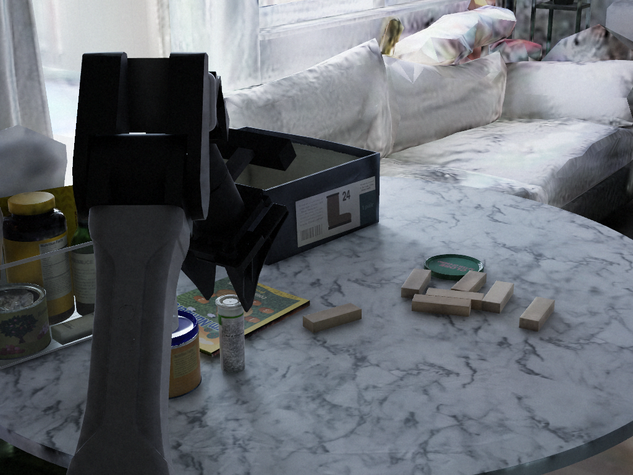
Along the camera's viewing axis, the small cylindrical container at column 235, row 322 is 4 ft out.
Along the camera's viewing axis, pixel column 107, row 155 is 2 ft out.
The camera is separated from pixel column 434, row 193 by 6 ft.
The estimated depth of the wooden block at column 322, row 316 from the camera is 4 ft.
The distance between the lens and pixel column 599, row 322 is 4 ft.
